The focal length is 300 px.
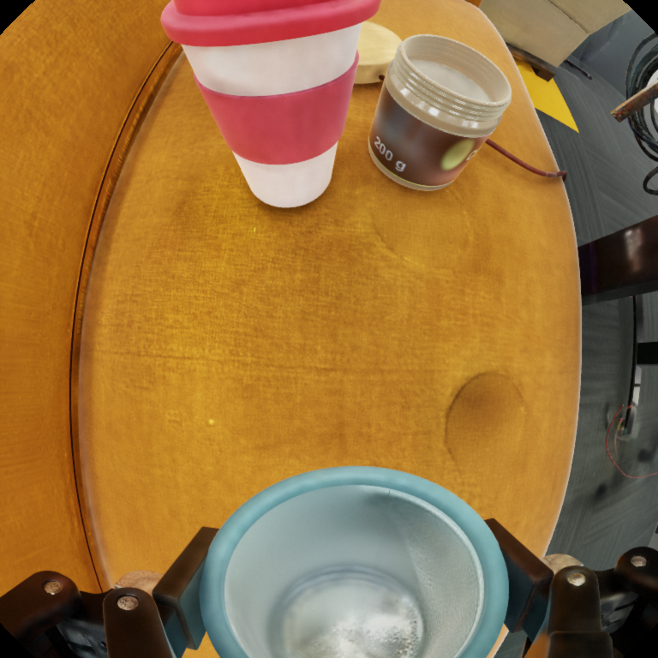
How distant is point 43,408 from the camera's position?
0.166 metres

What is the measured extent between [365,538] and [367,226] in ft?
0.667

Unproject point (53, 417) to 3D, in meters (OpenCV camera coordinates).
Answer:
(-0.235, 0.076, 0.176)

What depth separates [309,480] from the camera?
0.301ft

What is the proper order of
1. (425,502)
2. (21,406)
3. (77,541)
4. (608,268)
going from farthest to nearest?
(608,268), (77,541), (21,406), (425,502)

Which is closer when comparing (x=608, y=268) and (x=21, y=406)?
(x=21, y=406)

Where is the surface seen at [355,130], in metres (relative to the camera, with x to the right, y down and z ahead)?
(0.023, -0.178, 0.232)

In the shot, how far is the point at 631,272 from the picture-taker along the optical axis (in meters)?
0.242

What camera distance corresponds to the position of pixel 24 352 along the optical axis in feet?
0.484

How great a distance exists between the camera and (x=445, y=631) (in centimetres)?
6.2

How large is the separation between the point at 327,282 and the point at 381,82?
23.0 cm

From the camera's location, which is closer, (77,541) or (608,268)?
(77,541)

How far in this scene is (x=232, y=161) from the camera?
0.740 feet

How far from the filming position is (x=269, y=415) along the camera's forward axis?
20.3cm

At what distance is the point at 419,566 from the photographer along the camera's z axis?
0.095 m

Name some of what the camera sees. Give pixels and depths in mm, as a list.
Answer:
- cylindrical container (439,109): 138 mm

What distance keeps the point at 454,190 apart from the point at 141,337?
0.287 metres

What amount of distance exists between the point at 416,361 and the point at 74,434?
32.8 cm
